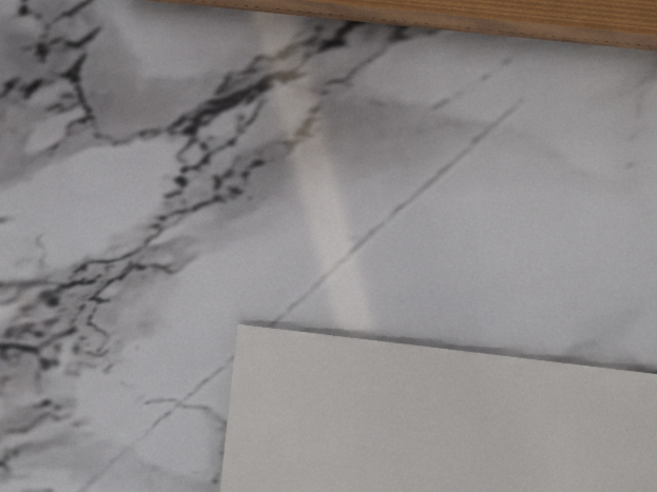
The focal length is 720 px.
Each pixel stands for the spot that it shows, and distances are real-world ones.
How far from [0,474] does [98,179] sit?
0.274 ft

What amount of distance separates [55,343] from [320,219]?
0.245 feet

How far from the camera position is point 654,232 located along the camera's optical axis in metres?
0.180

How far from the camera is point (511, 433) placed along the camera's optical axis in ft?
0.614

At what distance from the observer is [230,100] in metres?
0.173

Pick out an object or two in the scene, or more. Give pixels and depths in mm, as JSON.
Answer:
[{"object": "wooden tray", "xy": [379, 21], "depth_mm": 167}]

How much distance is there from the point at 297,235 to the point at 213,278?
0.024 meters

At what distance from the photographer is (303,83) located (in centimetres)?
17.3

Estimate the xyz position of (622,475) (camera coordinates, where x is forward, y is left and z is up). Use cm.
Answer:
(18.9, -7.7, -6.0)

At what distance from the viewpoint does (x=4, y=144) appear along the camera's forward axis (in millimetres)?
175

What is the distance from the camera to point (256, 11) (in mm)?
169

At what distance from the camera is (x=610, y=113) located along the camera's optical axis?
0.174 meters

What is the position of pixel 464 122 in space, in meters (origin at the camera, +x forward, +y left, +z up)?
(0.175, -0.033, 0.030)

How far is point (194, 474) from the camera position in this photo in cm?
19.1

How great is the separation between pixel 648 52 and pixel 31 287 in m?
0.161
